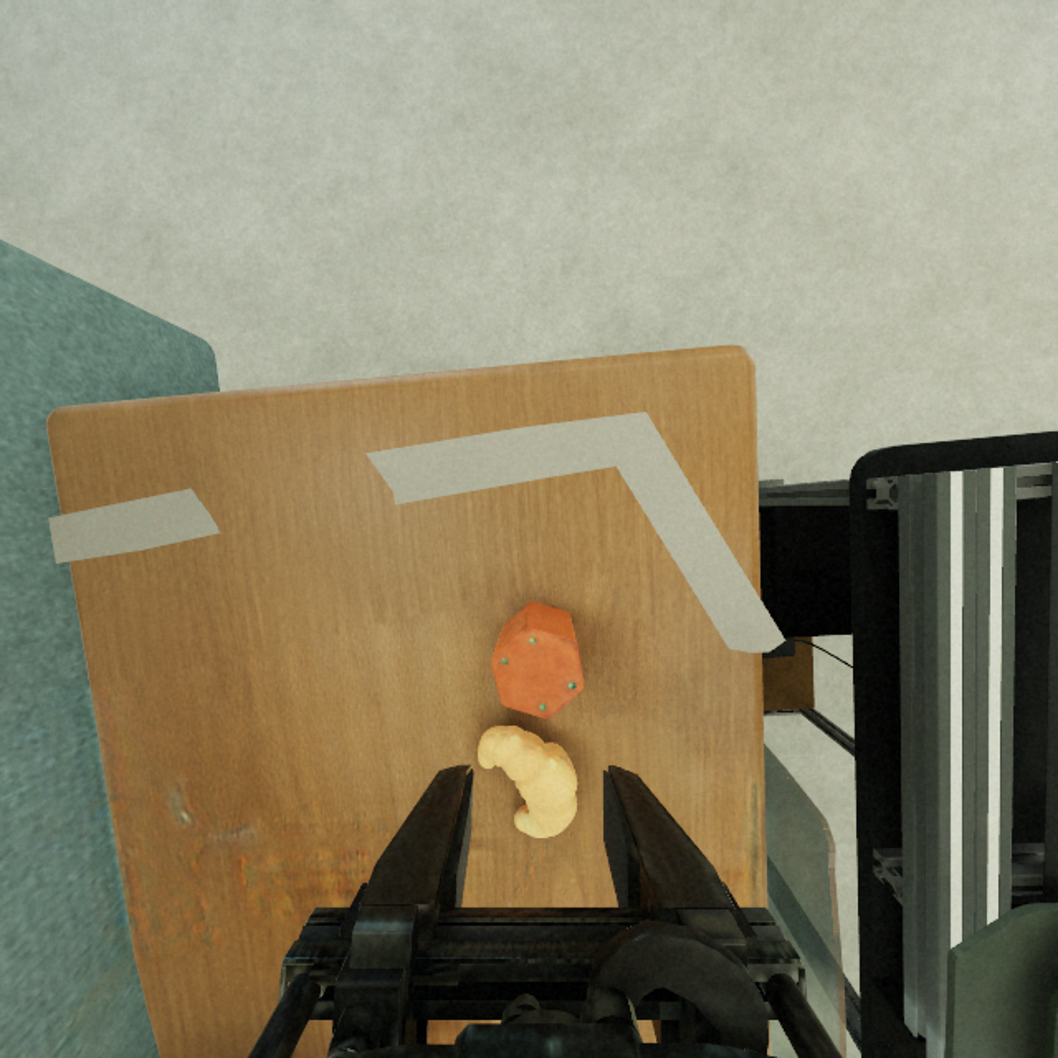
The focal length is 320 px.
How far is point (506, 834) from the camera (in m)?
0.194
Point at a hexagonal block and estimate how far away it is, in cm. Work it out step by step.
Pixel: (551, 650)
Edge pixels: (492, 668), (578, 653)
Size in the image = sqrt((578 - 492)^2 + (668 - 653)^2) = 87 px
Physical size: about 3.9 cm
Depth = focal length * physical size / size in the image = 320 * 3.9 / 87 = 14.3 cm
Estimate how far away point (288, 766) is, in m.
0.197
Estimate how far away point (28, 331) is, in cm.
18.9
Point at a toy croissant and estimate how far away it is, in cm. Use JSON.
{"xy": [557, 777], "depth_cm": 16.2}
